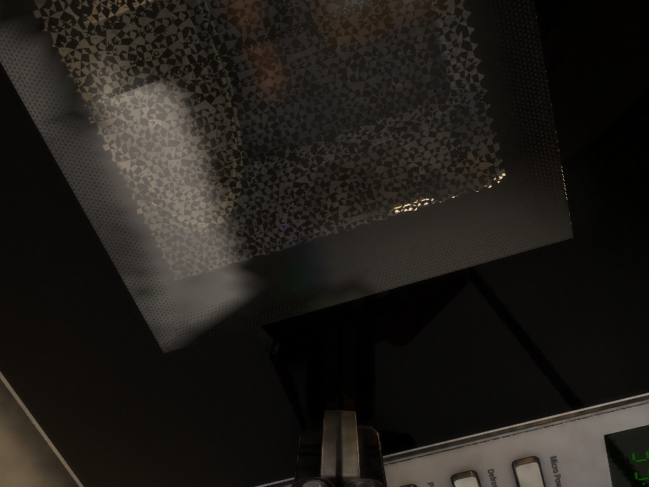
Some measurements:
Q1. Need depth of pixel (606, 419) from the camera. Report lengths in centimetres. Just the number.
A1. 17.5

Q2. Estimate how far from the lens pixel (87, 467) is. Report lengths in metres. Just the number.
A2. 0.191

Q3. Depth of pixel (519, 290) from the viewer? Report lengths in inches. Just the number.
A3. 6.1

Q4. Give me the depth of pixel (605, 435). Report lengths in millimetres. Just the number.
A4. 177

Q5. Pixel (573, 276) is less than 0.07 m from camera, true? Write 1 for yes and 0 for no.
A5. 0

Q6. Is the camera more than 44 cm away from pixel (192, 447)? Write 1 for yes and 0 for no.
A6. 0

